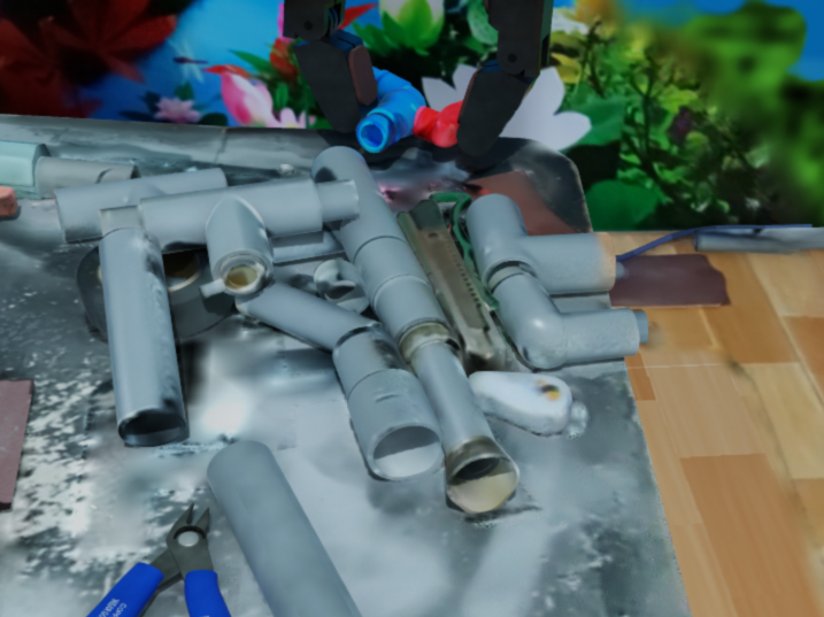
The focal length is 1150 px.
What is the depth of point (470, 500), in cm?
45.8
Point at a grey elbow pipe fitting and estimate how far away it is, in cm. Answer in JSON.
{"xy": [599, 333], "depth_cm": 52.8}
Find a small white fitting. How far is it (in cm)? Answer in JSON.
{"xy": [533, 399], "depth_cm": 49.3}
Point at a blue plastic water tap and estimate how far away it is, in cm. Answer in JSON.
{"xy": [436, 128], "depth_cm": 65.6}
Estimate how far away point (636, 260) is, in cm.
117.3
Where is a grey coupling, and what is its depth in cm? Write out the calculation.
Position in the image: (394, 398)
Endpoints: (350, 417), (423, 389)
Apparent span = sqrt((423 - 350)^2 + (417 - 389)^2) = 78 px
True span ≈ 3.2 cm
Distance from the camera = focal length * true span / apparent span = 1150 * 3.2 / 78 = 47.2 cm
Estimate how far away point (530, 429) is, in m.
0.50
